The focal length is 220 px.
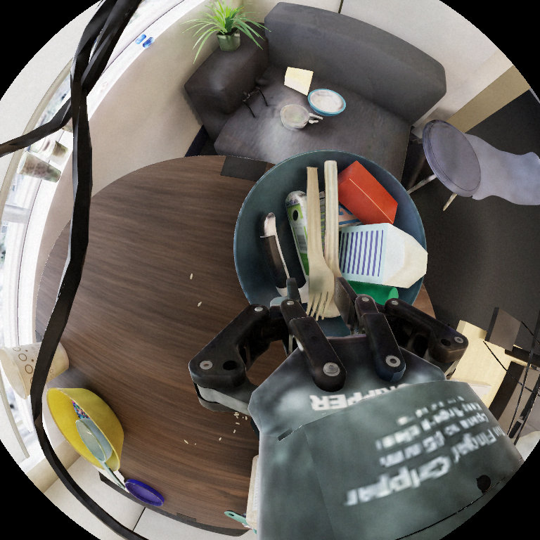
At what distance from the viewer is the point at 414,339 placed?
102 mm

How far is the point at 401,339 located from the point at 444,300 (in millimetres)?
1731

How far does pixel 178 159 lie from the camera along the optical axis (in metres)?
0.238

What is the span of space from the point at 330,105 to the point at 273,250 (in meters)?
1.159

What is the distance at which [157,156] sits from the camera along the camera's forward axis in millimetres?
917

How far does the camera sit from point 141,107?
632 mm

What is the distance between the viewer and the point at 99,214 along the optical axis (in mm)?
242

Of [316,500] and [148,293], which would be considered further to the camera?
[148,293]

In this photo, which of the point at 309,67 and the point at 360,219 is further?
the point at 309,67

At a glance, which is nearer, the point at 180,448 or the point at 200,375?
the point at 200,375

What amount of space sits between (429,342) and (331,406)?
2.67 inches

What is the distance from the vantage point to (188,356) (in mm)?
243

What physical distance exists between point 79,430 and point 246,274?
40.7cm

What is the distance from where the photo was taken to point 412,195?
1.284 metres

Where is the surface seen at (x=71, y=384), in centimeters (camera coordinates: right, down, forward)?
(-37.4, 21.7, 25.1)

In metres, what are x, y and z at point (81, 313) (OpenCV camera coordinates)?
(-0.290, 0.068, 0.246)
